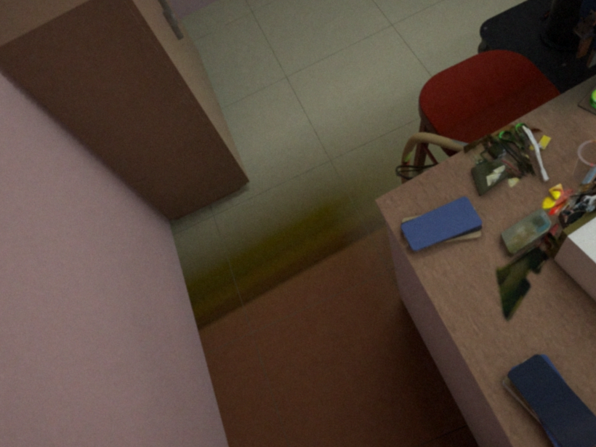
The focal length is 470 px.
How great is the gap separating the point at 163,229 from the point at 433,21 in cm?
167.4

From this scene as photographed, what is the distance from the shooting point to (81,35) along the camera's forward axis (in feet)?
4.410

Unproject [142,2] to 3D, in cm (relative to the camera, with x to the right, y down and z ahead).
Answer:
(-48.7, -68.9, 146.7)

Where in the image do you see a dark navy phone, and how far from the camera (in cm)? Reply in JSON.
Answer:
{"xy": [575, 421], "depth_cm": 86.0}

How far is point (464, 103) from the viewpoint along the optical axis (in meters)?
1.544

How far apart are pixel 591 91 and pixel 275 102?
152.2 cm

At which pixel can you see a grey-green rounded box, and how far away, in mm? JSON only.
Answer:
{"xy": [539, 224], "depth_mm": 1047}

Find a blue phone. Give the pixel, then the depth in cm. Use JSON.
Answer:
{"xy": [432, 227], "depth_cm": 110.4}

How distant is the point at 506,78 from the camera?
154.6 cm

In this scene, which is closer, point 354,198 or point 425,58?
point 354,198

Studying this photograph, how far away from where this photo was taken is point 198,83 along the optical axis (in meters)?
1.963

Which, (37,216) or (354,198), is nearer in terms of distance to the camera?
(37,216)

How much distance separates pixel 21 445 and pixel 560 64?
1.886 m

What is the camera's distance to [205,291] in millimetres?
2042

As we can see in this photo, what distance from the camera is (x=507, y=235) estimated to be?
3.456 feet

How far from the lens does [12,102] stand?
52.62 inches

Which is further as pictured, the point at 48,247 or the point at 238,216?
the point at 238,216

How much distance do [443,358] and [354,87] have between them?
1423 mm

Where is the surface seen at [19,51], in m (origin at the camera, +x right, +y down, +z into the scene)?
(-0.785, -0.486, 1.316)

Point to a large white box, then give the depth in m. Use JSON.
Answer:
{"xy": [588, 247], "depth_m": 0.904}

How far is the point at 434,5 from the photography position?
2442 millimetres
